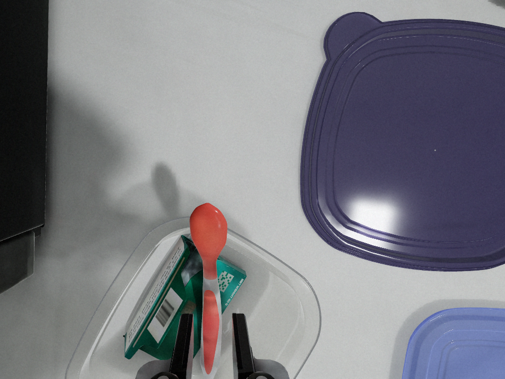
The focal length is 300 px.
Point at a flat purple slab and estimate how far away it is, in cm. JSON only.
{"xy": [391, 206], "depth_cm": 21.3}
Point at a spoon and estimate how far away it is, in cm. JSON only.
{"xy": [212, 226], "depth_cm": 15.2}
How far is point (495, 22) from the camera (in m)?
0.201
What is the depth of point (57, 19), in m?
0.222
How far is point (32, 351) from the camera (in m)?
0.253
